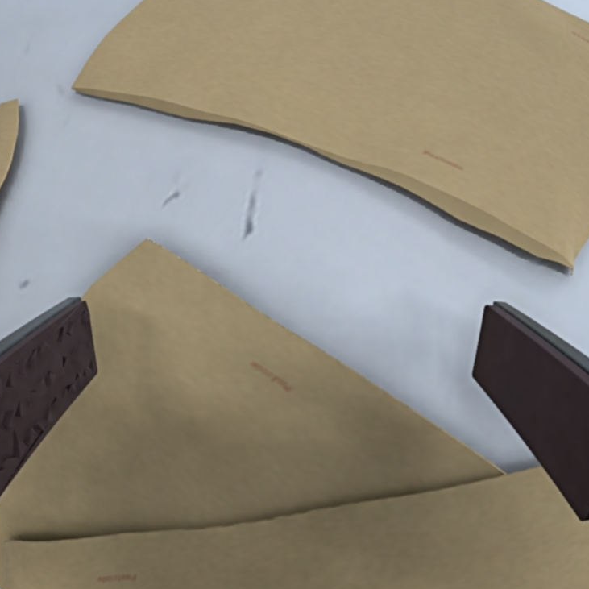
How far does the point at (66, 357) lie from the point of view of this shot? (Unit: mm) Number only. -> 83
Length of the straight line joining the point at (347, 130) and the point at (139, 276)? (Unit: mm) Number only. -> 90
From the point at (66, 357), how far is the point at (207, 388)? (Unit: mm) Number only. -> 55
